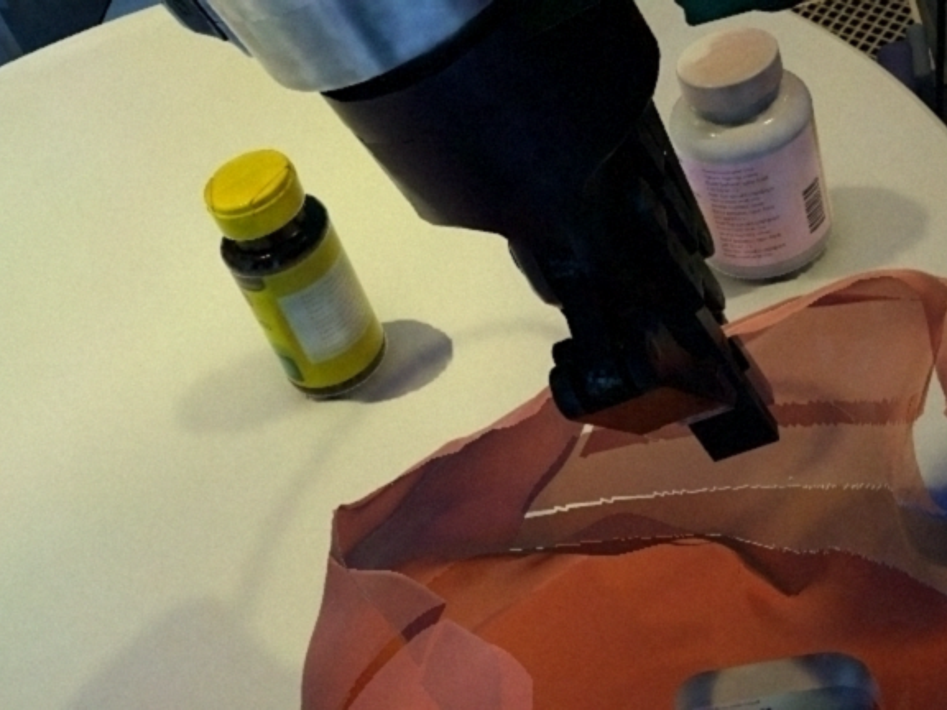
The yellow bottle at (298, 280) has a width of 5 cm.
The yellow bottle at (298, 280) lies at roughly 60 cm from the camera.
